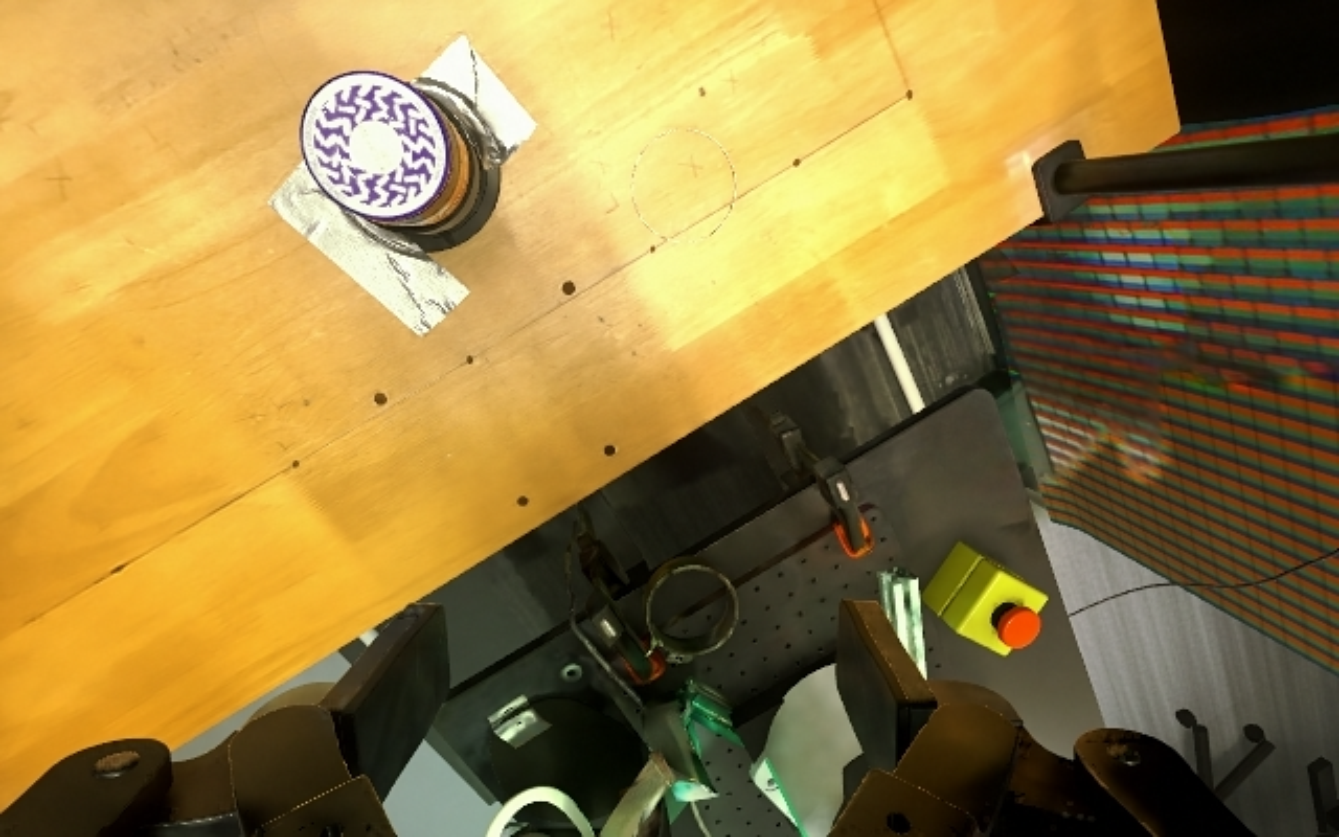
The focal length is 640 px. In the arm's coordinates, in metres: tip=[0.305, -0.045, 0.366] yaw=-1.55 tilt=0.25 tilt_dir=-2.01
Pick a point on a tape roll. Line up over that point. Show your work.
Tape roll: pixel (724, 628)
Going straight down, the gripper lands at: (557, 344)
Gap right in the image ≈ 0.133 m
Gap up in the image ≈ -0.259 m
Image right, in the arm's axes = (cos(yaw), sin(yaw)) = (cos(-1.55), sin(-1.55)) = (0.021, -1.000)
Image up, in the arm's axes = (-sin(yaw), cos(yaw)) = (1.000, 0.021)
Move = gap right × image right + gap up × image up = 0.133 × (0.021, -1.000) + (-0.259) × (1.000, 0.021) = (-0.256, -0.138) m
Goal = tip + move = (0.305, -0.045) + (-0.256, -0.138) = (0.049, -0.183) m
Distance to move = √((-0.256)² + (-0.138)²) = 0.291 m
Lined up before moving (within 0.02 m)? 0.291 ≥ 0.02, so no
